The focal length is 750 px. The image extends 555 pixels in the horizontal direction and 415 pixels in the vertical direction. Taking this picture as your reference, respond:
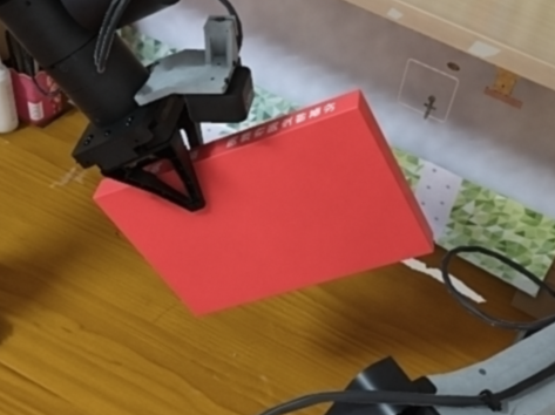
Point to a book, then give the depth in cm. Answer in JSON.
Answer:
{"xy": [339, 178], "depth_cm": 58.6}

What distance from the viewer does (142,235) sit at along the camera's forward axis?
0.66m

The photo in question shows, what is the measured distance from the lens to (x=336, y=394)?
35.9cm

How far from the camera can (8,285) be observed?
931mm

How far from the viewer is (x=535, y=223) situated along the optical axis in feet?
3.23

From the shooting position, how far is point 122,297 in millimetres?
935

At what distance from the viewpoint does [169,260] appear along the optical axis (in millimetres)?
675

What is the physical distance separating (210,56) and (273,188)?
0.12 metres

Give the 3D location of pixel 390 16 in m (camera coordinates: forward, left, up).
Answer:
(0.587, -0.089, 0.150)

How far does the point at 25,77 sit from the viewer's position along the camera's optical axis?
108.8 centimetres

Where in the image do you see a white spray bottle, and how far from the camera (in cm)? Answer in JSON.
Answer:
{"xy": [1, 86], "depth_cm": 107.2}

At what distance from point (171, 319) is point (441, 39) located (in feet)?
1.65

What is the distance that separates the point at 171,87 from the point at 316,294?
0.49 meters

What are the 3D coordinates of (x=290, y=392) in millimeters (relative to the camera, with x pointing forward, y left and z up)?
(860, -16, -213)

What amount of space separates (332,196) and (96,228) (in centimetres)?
49.9

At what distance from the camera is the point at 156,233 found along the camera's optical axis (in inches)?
25.77
